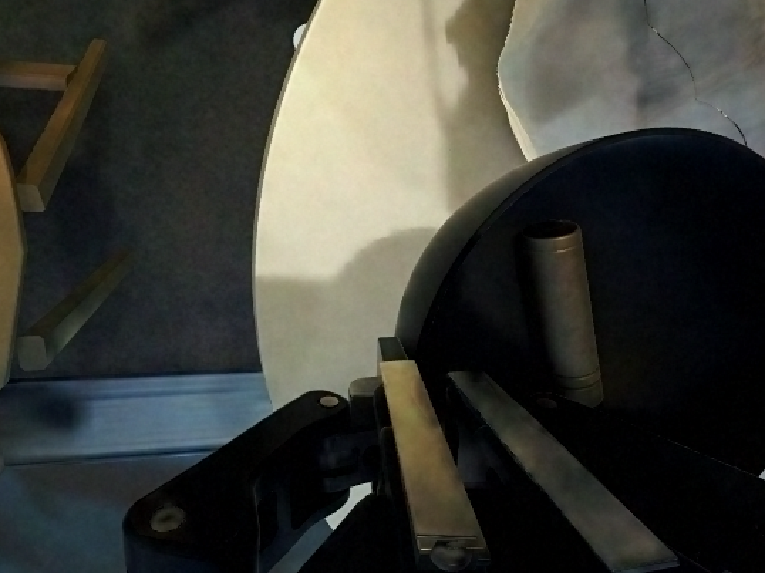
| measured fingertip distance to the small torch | 8.6 centimeters |
